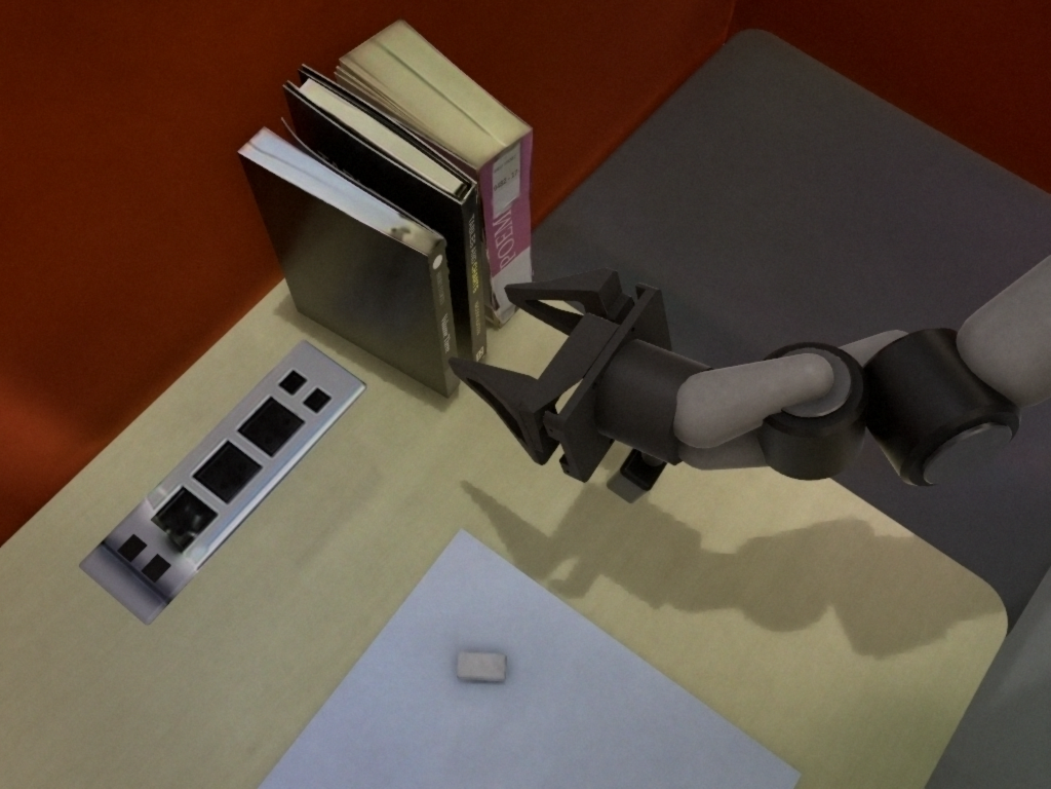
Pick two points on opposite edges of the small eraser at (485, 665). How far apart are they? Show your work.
Physical size ≈ 3.3 cm
Opposite edges: (456, 664), (505, 667)
Size in pixels = sqrt((505 - 456)^2 + (667 - 664)^2) = 49 px
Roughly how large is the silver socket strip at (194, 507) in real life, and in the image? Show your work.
Physical size ≈ 23.0 cm
Opposite edges: (113, 595), (333, 359)
Size in pixels = sqrt((333 - 113)^2 + (595 - 359)^2) = 323 px
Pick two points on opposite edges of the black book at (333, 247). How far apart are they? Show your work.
Physical size ≈ 16.7 cm
Opposite edges: (249, 184), (455, 337)
Size in pixels = sqrt((455 - 249)^2 + (337 - 184)^2) = 257 px
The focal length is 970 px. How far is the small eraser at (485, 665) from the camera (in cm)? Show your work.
Distance from the camera = focal length * physical size / size in pixels = 970 * 3.3 / 49 = 65.3 cm
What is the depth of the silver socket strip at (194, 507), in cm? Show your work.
Distance from the camera = focal length * physical size / size in pixels = 970 * 23.0 / 323 = 69.1 cm
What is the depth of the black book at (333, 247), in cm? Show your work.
Distance from the camera = focal length * physical size / size in pixels = 970 * 16.7 / 257 = 63.0 cm
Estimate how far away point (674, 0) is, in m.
1.167
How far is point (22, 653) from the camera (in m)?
0.651
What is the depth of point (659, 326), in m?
0.554
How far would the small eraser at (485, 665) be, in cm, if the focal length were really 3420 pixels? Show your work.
Distance from the camera = focal length * physical size / size in pixels = 3420 * 3.3 / 49 = 230.3 cm
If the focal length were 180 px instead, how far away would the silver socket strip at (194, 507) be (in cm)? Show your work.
Distance from the camera = focal length * physical size / size in pixels = 180 * 23.0 / 323 = 12.8 cm
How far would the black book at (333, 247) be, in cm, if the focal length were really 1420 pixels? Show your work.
Distance from the camera = focal length * physical size / size in pixels = 1420 * 16.7 / 257 = 92.3 cm
